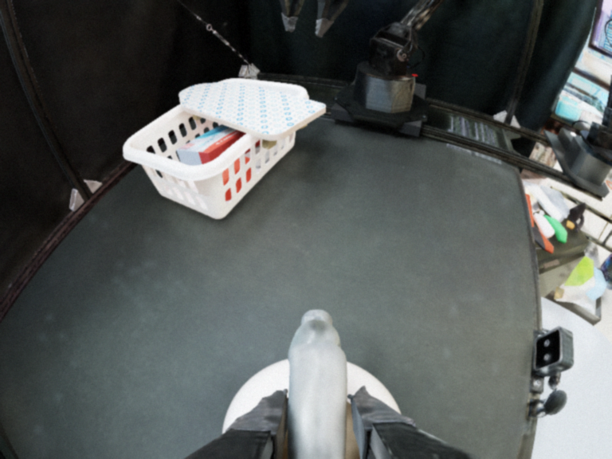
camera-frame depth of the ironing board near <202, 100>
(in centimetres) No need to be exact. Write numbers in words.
Forty-three centimetres

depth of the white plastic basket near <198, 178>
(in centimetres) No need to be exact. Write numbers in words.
Thirty-two centimetres

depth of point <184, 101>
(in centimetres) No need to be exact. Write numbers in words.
Forty-three centimetres

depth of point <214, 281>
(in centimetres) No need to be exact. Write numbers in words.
Thirty-five centimetres

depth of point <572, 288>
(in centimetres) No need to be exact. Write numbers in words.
Seventy-one centimetres

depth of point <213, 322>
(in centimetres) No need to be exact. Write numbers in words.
Thirty-one centimetres

